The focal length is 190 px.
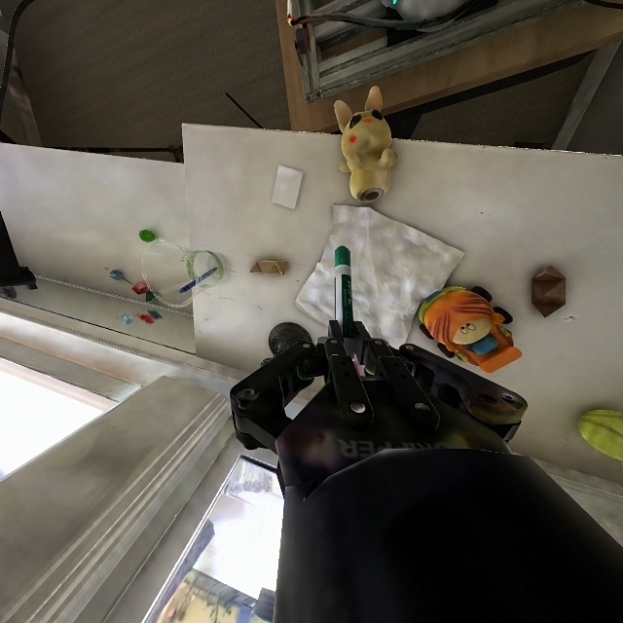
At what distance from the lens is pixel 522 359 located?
0.994 ft

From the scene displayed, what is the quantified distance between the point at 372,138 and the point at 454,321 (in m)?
0.246

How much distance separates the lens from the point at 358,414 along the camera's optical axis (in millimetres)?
70

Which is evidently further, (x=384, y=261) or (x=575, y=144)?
(x=575, y=144)

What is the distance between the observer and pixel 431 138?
3.432 feet

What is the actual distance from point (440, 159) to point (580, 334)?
0.316 m

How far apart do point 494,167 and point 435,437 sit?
338mm

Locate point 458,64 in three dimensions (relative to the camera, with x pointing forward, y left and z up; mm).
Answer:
(374, -282, 475)

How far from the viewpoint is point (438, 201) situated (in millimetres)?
265

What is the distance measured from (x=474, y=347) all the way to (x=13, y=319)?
959mm

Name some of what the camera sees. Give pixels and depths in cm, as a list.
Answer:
- orange toy car (487, 348): 25.7 cm
- white rectangular tile (289, 193): 30.3 cm
- yellow toy (365, 157): 23.7 cm
- clear container (160, 272): 30.2 cm

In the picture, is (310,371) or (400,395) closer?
(400,395)

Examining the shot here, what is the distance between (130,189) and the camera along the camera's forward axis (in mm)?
597

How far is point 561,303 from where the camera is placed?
25.2 centimetres

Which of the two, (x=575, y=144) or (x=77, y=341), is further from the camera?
(x=575, y=144)

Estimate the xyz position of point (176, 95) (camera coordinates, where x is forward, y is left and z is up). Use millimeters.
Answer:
(1255, 872, 1394)

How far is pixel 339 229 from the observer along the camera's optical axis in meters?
0.304

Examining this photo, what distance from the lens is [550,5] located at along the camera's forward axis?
1.031 feet
